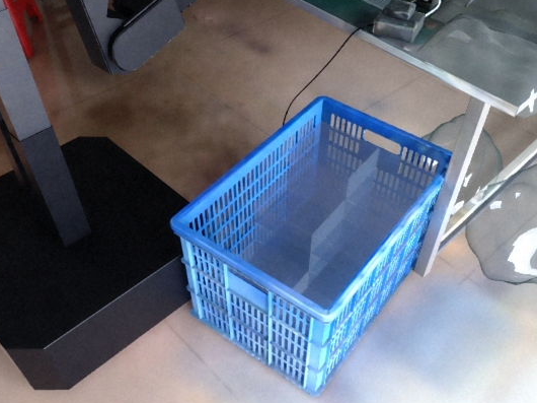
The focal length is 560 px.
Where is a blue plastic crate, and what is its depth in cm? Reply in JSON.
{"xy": [237, 319], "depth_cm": 148.6}
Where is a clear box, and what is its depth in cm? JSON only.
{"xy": [303, 256], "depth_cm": 161.6}
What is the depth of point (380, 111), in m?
2.296
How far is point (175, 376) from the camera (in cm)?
151.5
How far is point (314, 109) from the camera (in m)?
1.653
